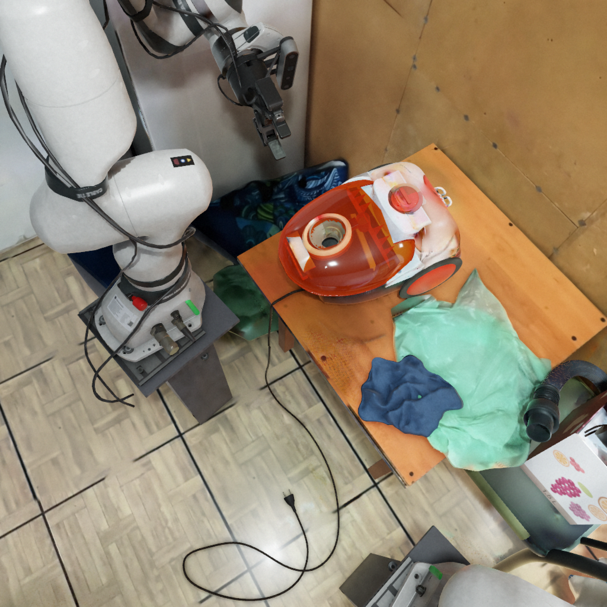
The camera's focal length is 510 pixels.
(1) Which would the camera see as farther away: the black power cord at column 288, row 499 or the vacuum hose at column 546, row 412?
[1] the vacuum hose [2] the black power cord
Solution: 2
(2) Report the depth value at the blue cloth at column 395, row 387.
[1] 288.5 cm [2] 169.2 cm [3] 99.2 cm [4] 492.0 cm
Solution: 3
(3) the spot at column 354, row 590 further than 80 cm from cam
[1] Yes [2] No
Solution: 1
(4) Straight-line distance, the black power cord at column 288, row 499 to the blue cloth at column 395, row 387?
[1] 118.5 cm [2] 73.8 cm
Solution: 2
(5) Give me the depth of the spot at column 482, row 574.
[1] 204.3 cm [2] 54.1 cm [3] 105.1 cm [4] 397.3 cm
Solution: 2
